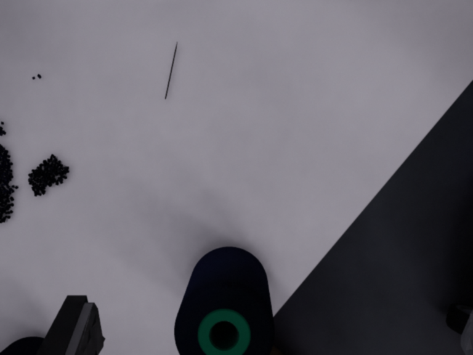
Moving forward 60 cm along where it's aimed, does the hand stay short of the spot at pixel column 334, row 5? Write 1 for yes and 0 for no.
0
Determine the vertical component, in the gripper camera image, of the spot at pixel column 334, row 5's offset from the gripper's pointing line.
1.5 cm up
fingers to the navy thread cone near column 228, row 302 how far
14.8 cm
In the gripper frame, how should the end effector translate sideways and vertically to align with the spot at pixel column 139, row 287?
9.0 cm left, 18.2 cm down
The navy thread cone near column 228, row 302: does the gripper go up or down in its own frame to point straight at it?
down
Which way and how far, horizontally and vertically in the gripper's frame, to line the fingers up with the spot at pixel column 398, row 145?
11.9 cm right, 8.1 cm down
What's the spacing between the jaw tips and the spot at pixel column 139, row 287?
28.1 cm
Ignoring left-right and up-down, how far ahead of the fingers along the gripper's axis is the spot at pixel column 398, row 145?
25.1 cm
